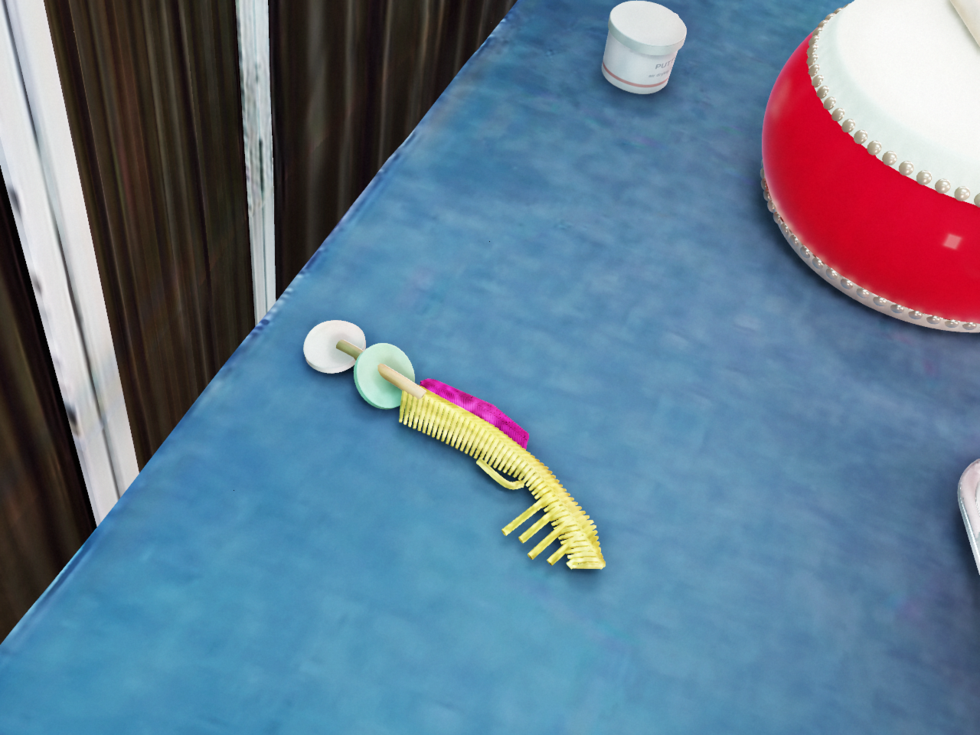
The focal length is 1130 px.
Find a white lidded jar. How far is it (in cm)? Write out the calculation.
Location: (643, 69)
Edge pixels: (603, 56), (668, 76)
Size in the image = sqrt((668 - 603)^2 + (76 - 56)^2) = 68 px
Physical size: about 5.1 cm
Depth = focal length * physical size / size in the image = 1130 * 5.1 / 68 = 84.8 cm
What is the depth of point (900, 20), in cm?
71.5
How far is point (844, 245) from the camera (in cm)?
68.2
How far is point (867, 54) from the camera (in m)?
0.685
